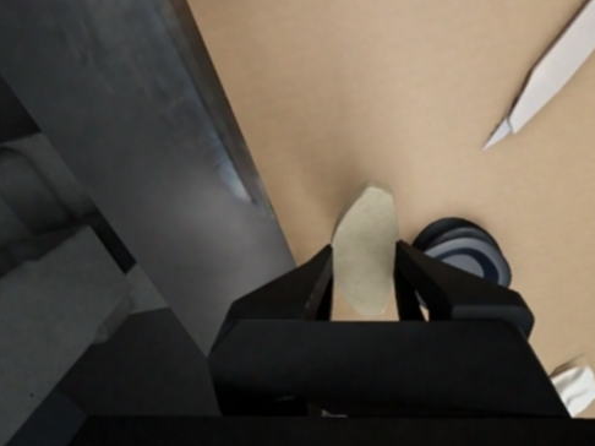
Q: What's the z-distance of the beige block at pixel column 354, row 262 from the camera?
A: about 14.8 cm
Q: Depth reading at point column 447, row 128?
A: about 17.2 cm
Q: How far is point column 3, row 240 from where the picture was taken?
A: about 75.2 cm
